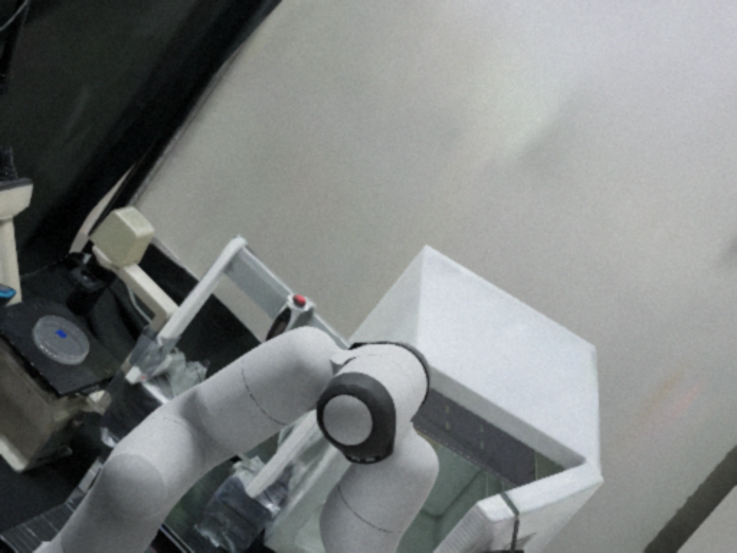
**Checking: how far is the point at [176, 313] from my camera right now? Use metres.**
4.00 m.

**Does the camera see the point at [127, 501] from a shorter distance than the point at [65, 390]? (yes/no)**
Yes.

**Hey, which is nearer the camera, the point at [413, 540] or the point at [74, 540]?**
The point at [74, 540].

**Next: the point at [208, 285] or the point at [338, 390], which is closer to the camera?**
The point at [338, 390].

